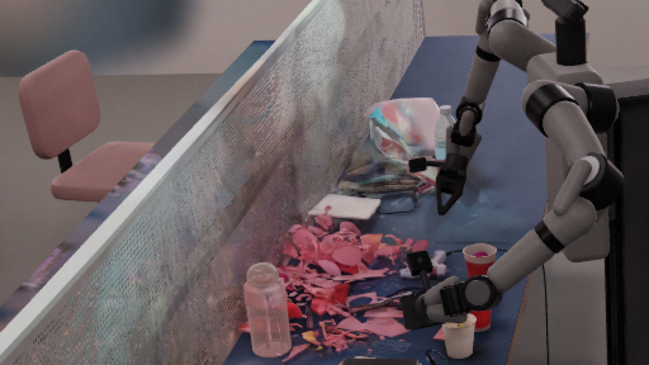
depth of the pink disc seen at x=345, y=254
[A] 12.20m
[B] 6.54m
[C] 3.51m
[D] 22.76m
Answer:
C
Is point x=396, y=131 more distant from the camera than 5m?
[A] No
[B] Yes
Answer:
A
Report the depth value at the pink water bottle seen at x=260, y=322.
[A] 2.13m
[B] 3.13m
Answer:
B
How far back from the lens is point x=636, y=233?
[A] 1.73m
[B] 10.25m
[C] 5.66m
[D] 3.13m
Answer:
D
